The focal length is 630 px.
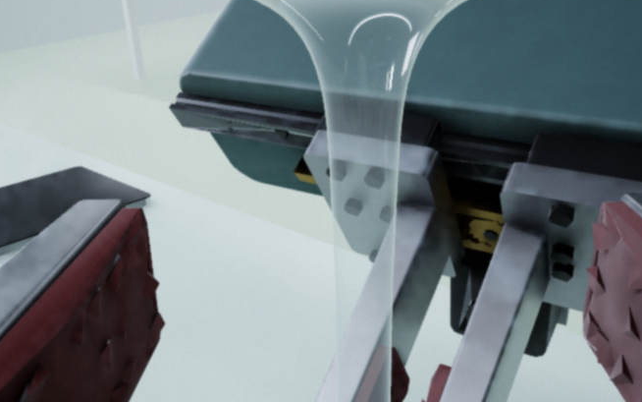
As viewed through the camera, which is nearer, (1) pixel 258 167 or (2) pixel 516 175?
(2) pixel 516 175

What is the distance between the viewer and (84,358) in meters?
0.05

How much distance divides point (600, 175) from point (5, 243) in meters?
0.53

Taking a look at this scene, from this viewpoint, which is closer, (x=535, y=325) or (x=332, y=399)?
(x=332, y=399)

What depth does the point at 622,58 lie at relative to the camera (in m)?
0.11

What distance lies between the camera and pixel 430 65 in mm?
120

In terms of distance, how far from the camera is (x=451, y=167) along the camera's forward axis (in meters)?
0.12

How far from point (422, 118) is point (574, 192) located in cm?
3.1

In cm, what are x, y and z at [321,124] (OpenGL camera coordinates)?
(0.0, 1.5, -12.4)

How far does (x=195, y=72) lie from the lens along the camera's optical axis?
0.14 m

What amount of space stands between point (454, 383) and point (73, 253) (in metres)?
0.06

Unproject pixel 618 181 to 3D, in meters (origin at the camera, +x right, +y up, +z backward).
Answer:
(0.046, 0.003, -0.097)

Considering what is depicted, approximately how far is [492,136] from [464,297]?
0.05 meters

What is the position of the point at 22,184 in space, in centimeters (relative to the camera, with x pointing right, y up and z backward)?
(-30.3, 1.7, -64.4)

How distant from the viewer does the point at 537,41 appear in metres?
0.12

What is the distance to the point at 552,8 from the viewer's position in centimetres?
11.8

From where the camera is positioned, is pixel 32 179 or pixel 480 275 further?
pixel 32 179

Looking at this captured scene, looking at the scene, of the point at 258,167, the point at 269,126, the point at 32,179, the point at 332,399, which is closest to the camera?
the point at 332,399

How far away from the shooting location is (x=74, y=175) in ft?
2.17

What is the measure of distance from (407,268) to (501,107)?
0.03 meters

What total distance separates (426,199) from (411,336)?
0.086ft

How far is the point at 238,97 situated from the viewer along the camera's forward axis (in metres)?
0.14

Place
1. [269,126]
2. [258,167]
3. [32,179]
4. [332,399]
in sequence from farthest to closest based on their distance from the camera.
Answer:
[32,179], [258,167], [269,126], [332,399]
